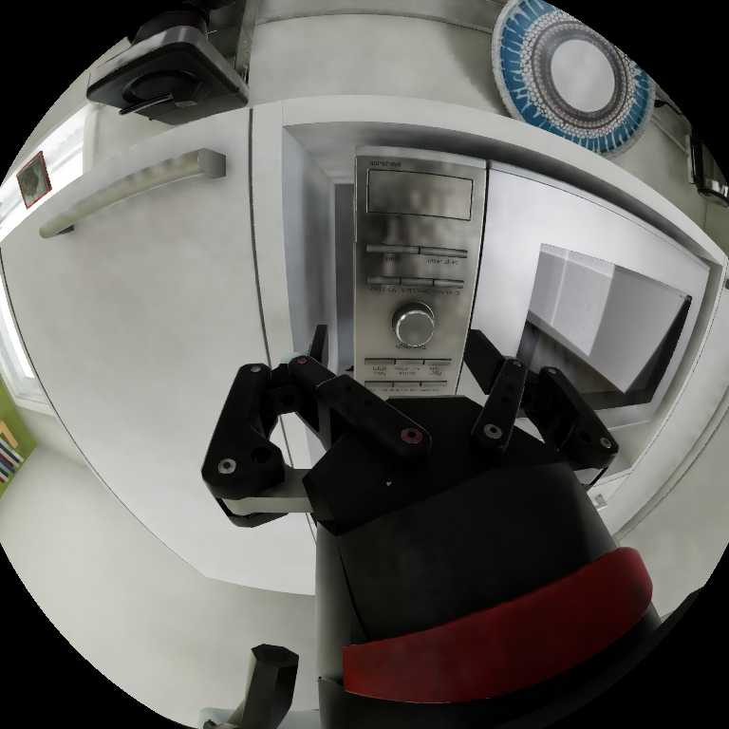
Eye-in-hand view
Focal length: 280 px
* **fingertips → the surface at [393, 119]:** 5.2 inches
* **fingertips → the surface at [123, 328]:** 8.9 inches
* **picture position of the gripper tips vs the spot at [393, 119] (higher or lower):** lower
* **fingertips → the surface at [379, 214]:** 3.0 inches
